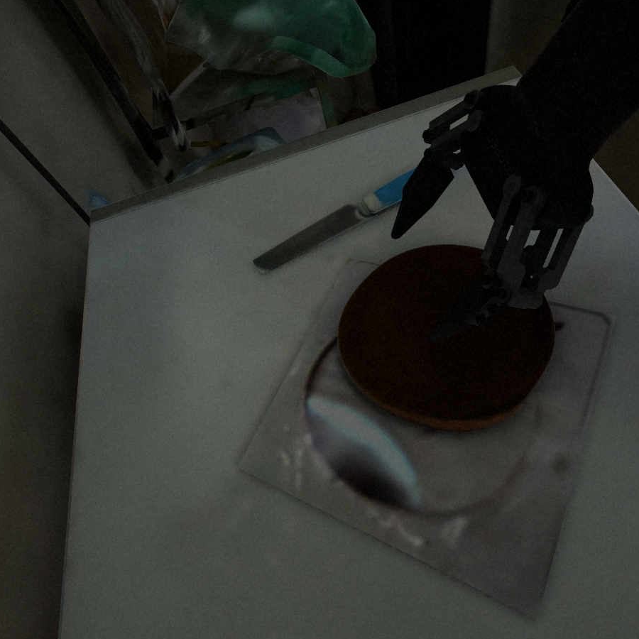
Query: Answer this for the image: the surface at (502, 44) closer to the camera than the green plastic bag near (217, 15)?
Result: no
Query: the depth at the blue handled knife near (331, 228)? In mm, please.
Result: 469 millimeters
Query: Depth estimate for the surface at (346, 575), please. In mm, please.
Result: 309 millimeters
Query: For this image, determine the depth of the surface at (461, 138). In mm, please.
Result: 267 millimeters
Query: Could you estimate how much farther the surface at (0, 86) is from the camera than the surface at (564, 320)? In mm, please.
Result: 186 millimeters
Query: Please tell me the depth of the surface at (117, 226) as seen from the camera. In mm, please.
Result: 545 millimeters
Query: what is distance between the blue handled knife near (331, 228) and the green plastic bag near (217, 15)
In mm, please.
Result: 475 millimeters
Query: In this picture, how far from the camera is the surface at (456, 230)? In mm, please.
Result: 439 millimeters
